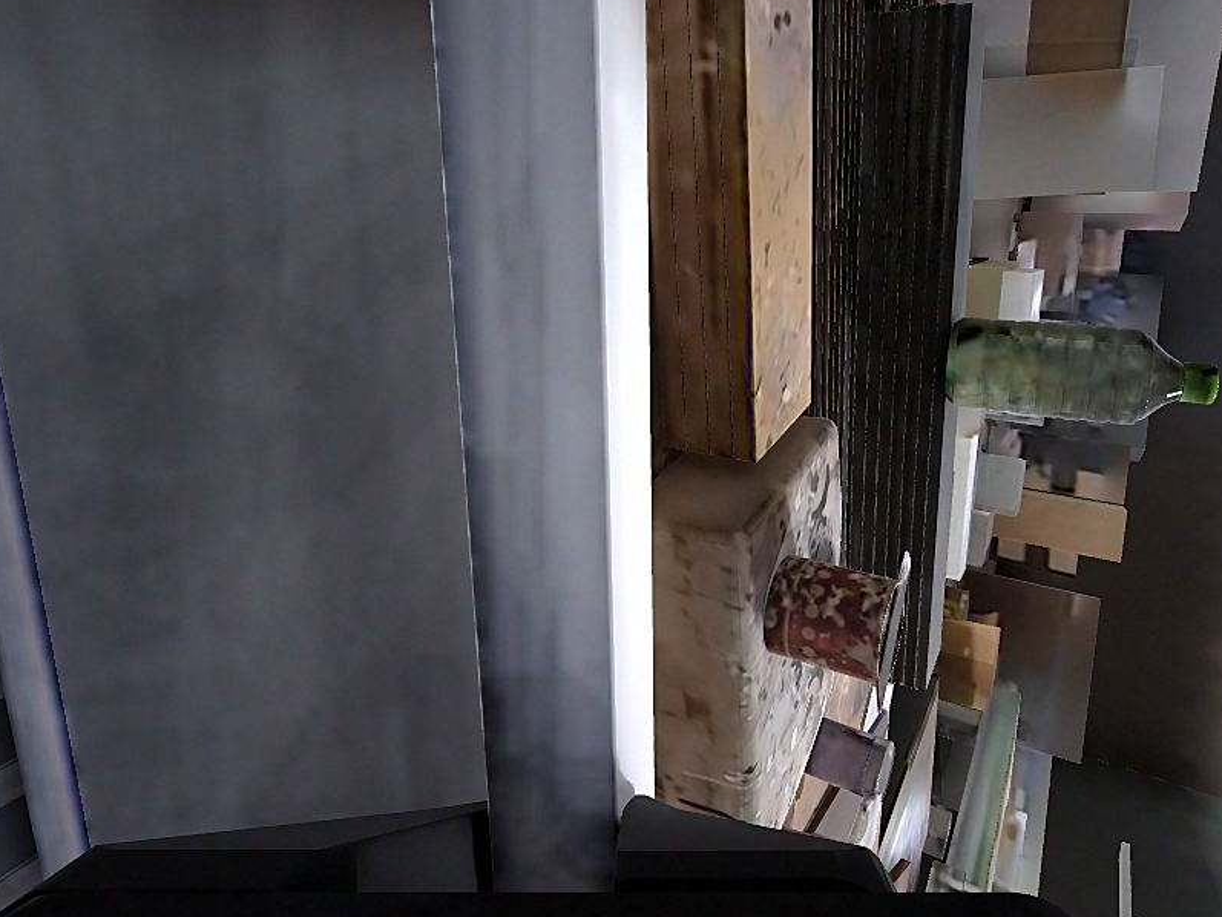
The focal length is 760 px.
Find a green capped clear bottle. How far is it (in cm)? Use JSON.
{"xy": [1018, 361], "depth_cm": 62.4}
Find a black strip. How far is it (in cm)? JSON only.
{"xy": [952, 296], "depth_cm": 65.9}
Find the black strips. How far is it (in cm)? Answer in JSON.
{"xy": [908, 167], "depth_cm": 64.1}
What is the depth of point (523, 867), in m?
0.084
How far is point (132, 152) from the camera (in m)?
0.106
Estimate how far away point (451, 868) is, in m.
0.077
